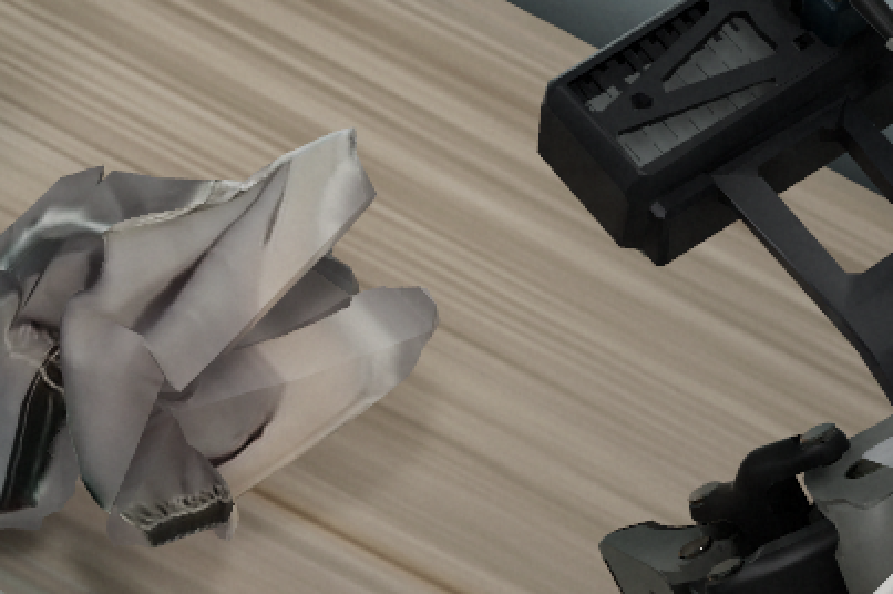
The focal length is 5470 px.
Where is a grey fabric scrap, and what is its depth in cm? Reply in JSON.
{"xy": [267, 335], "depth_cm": 134.1}
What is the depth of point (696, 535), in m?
1.145
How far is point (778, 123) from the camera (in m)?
1.072
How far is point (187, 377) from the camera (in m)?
1.321
